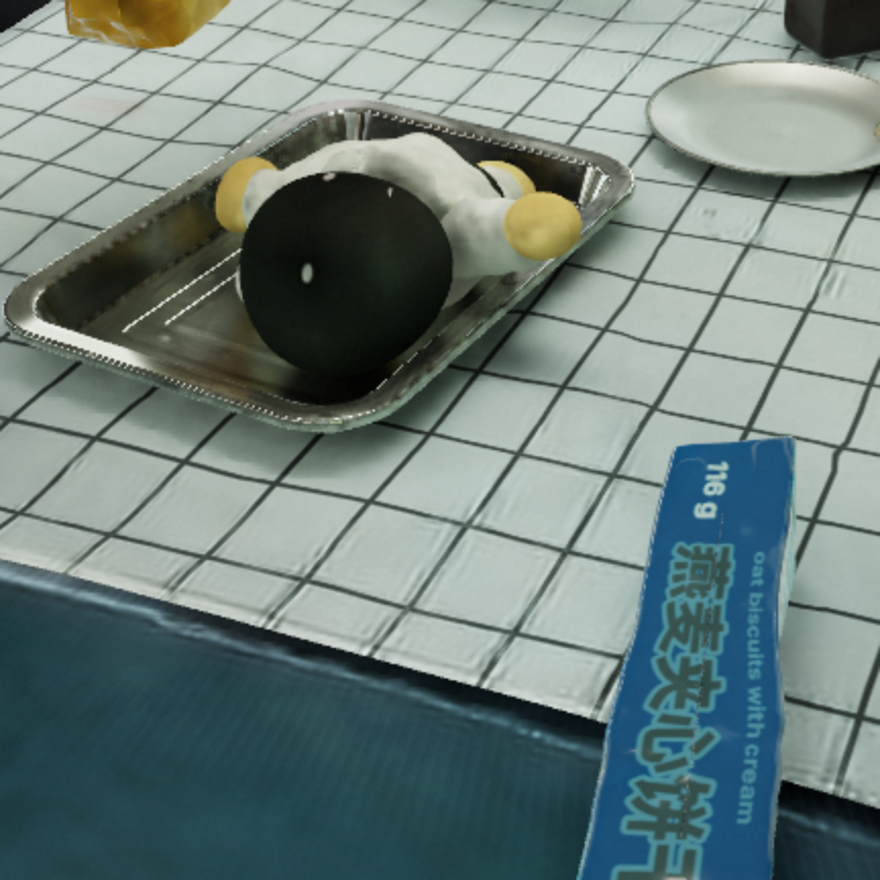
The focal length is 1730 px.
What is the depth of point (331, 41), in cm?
94.5
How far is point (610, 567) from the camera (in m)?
0.575
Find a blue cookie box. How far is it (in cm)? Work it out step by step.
Position in the image: (689, 646)
Edges: (625, 652), (782, 667)
Apparent span = sqrt((782 - 625)**2 + (667 - 652)**2) = 158 px
Real span ~ 4.2 cm
Distance = focal length * real span / apparent span = 1730 * 4.2 / 158 = 46.0 cm
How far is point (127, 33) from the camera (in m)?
0.685
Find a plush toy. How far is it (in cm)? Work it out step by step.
Position in the image: (351, 306)
Edges: (236, 277), (580, 219)
Apparent span = sqrt((580 - 236)**2 + (277 - 219)**2) = 349 px
Real span ~ 12.9 cm
Distance = focal length * real span / apparent span = 1730 * 12.9 / 349 = 63.9 cm
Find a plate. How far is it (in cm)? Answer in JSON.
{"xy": [775, 113], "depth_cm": 87.0}
